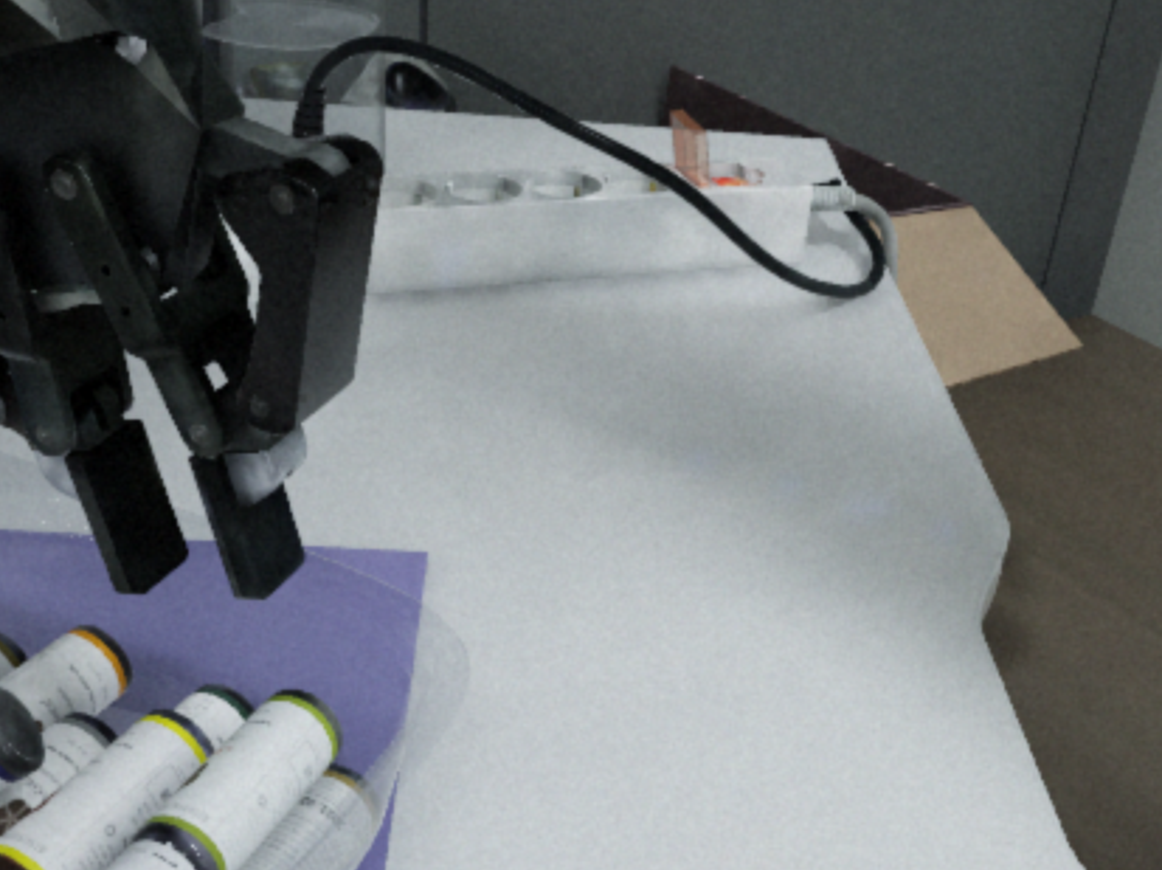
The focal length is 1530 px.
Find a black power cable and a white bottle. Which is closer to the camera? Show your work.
Black power cable: pixel (564, 119), depth ≈ 64.5 cm
White bottle: pixel (195, 829), depth ≈ 35.5 cm
Depths: 35.5 < 64.5
Closer: white bottle
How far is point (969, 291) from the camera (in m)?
1.530
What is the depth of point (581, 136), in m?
0.647
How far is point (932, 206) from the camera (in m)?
1.583
